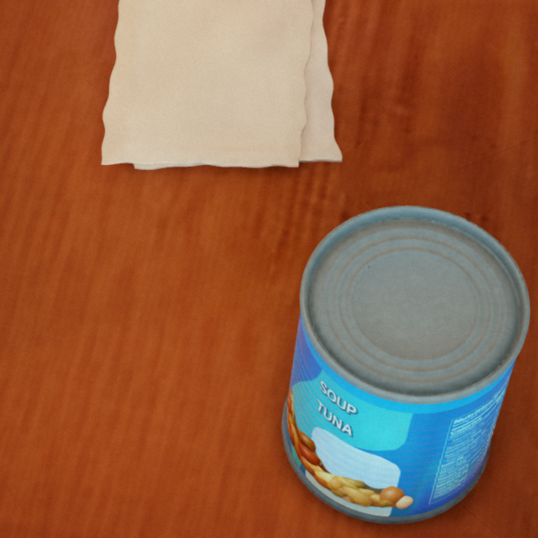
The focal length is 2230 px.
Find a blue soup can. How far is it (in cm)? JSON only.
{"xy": [439, 469], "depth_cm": 67.0}
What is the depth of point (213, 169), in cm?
76.4
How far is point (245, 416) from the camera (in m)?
0.71
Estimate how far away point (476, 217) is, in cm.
75.9
